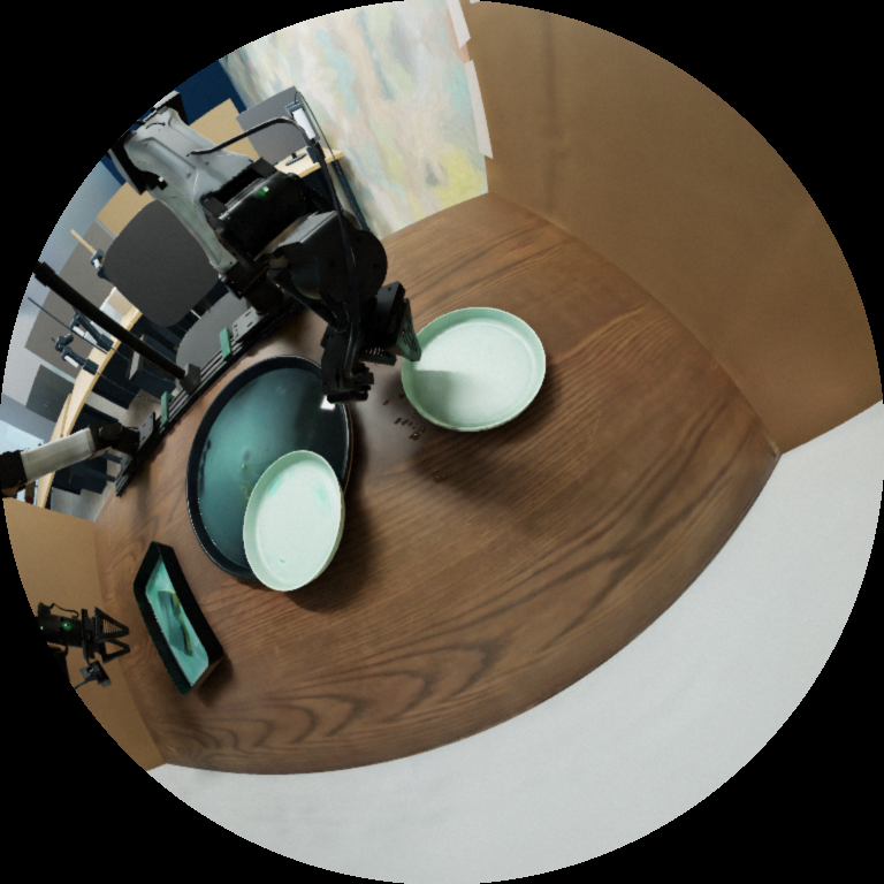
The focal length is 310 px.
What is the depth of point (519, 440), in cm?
36.1
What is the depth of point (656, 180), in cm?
23.1
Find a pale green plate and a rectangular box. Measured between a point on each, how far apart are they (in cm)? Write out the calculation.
Pale green plate: at (492, 385), depth ≈ 37.6 cm
Rectangular box: at (153, 569), depth ≈ 39.2 cm
Gap across the image ≈ 74.2 cm
Depth gap = 39.2 - 37.6 = 1.6 cm
Distance = √(gap across the image² + depth gap²) = √(74.2² + 1.6²) = 74.2 cm
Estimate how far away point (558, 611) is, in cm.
29.0
